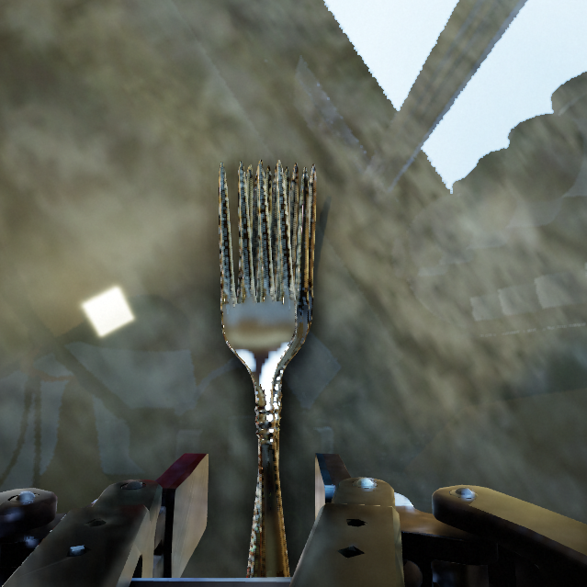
How far from the camera would you say the fork at (x=244, y=332) is, in millimeters? about 144 millimetres
How far from the camera would you say the spot at pixel (x=308, y=320) is, in millimeters? about 149 millimetres
How far from the camera would you say the spot at pixel (x=524, y=555) is, in millimeters? about 66 millimetres
How far from the camera would you say the spot at pixel (x=434, y=553) is, in millimeters? about 77 millimetres
How far from the camera would you say the spot at pixel (x=151, y=528) is, in millimeters? about 71 millimetres
How far from the camera would you say the spot at pixel (x=457, y=519) is, in millimeters? about 76 millimetres
How far does the camera sit from the spot at pixel (x=168, y=536), in millimeters? about 93 millimetres
